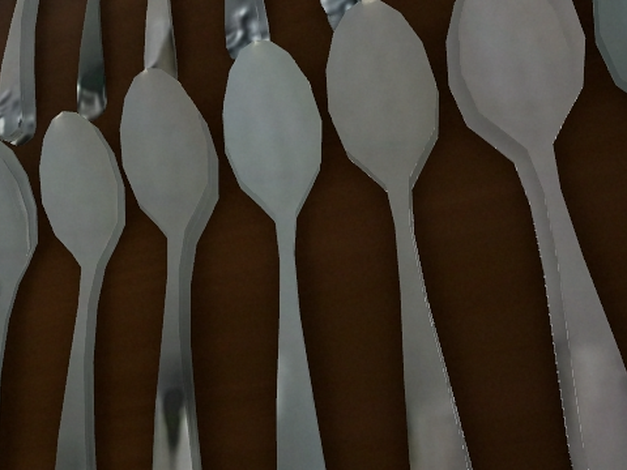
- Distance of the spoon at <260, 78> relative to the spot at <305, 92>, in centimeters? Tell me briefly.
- 2.2 cm or so.
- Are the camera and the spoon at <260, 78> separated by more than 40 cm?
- no
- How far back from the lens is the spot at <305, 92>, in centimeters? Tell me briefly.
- Close to 21.1 cm.
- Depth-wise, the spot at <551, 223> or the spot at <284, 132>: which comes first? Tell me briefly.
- Looks like the spot at <551, 223>.
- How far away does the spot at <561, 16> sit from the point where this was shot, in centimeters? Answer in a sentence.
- It's roughly 18.3 cm from the lens.
